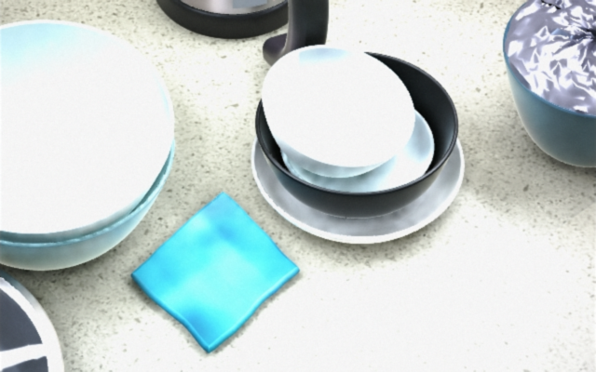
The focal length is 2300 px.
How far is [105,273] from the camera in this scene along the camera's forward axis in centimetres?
190.0

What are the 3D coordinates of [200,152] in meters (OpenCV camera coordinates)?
(-0.084, -0.029, 1.993)

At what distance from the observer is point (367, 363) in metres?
1.846

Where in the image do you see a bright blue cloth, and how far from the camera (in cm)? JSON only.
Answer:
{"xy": [236, 270], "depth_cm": 189.5}

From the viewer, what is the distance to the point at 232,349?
1851 millimetres

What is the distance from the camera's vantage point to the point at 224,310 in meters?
1.866

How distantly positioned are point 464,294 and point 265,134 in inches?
8.47

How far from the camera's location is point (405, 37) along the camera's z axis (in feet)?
6.871

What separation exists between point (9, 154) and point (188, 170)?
15.3 cm

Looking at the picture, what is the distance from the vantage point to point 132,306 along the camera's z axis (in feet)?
6.161

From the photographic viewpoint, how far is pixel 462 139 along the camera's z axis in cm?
201.2

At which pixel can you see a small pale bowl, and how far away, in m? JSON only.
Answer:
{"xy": [345, 99], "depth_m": 1.979}

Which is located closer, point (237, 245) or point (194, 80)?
point (237, 245)

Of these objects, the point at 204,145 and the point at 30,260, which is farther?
the point at 204,145

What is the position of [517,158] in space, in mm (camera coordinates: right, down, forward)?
(190, -24, 1998)

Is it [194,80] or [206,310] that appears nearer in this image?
[206,310]

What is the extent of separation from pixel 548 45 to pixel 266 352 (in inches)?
13.96

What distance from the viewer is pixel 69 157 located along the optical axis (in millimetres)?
1947

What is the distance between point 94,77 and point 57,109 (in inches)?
1.81
